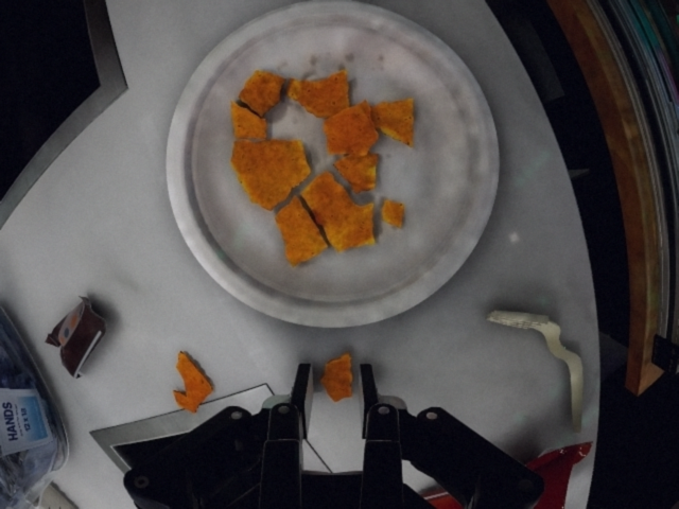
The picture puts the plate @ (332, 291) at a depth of 139 mm.
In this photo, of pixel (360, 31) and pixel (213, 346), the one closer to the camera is pixel (360, 31).
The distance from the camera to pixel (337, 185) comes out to 136 mm.
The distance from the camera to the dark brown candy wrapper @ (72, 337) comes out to 143 mm.
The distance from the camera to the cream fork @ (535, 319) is 137 mm.
